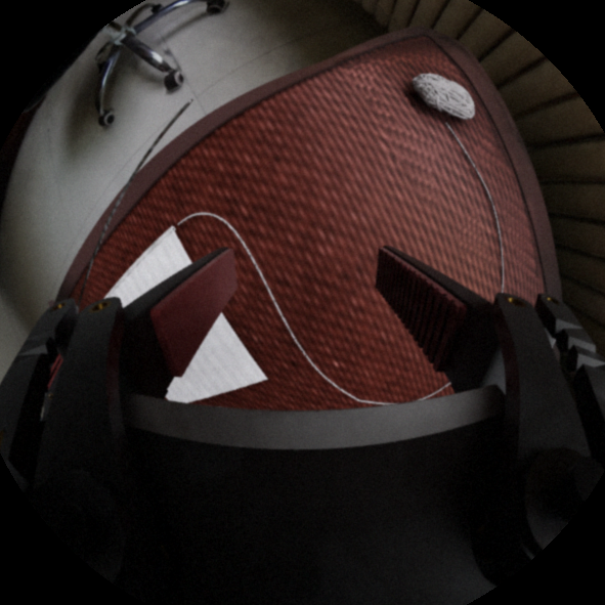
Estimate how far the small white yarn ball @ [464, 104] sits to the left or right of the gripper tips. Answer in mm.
right by 118 millimetres

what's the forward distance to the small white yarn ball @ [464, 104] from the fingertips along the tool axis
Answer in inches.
approx. 1.3 inches

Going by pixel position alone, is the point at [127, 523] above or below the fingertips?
below

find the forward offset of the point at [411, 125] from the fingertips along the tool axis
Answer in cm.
approx. 5.6 centimetres

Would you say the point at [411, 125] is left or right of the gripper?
right

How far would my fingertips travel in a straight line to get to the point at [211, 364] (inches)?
approx. 6.6 inches

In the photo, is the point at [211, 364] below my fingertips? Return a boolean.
true

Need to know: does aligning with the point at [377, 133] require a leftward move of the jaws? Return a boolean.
false

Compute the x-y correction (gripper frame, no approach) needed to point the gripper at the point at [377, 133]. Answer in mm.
right by 54 millimetres / up by 89 millimetres

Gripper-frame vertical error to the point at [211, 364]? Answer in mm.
down by 121 millimetres

